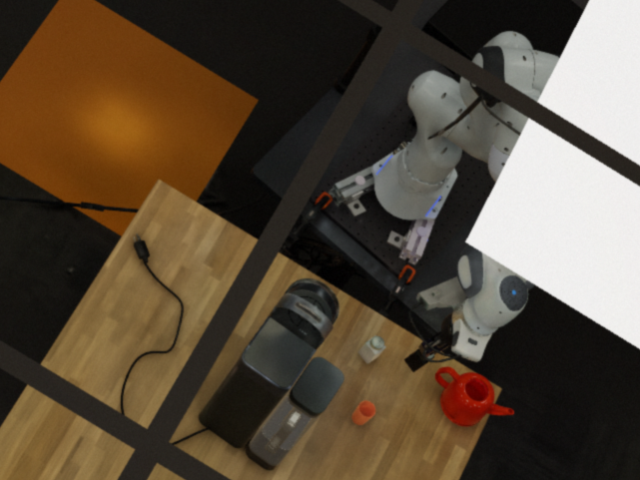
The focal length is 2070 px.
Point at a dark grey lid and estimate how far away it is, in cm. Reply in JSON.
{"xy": [310, 398], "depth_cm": 415.9}
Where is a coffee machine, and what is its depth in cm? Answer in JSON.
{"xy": [305, 308], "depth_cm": 410.7}
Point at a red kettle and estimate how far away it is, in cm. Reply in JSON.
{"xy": [455, 395], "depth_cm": 455.5}
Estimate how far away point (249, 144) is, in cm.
568.4
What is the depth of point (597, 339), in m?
5.759
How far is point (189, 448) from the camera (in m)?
4.373
